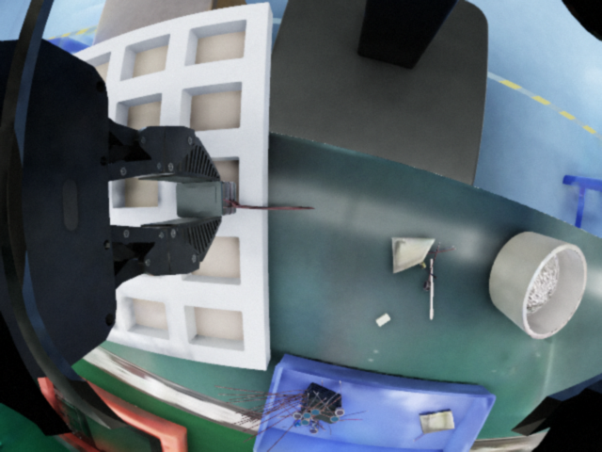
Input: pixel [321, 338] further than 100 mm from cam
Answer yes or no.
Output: yes
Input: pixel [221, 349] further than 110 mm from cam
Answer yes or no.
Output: yes
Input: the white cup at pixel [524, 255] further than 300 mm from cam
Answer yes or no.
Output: no
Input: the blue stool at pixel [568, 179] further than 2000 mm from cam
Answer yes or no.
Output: no
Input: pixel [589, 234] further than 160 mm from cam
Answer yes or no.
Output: yes
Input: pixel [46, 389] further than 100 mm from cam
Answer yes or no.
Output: yes
